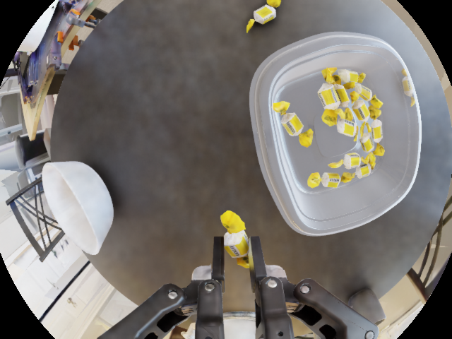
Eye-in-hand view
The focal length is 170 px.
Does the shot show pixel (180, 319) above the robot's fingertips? no
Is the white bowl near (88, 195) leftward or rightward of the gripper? left
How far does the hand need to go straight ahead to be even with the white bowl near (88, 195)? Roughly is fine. 2 in
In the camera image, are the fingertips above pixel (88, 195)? no
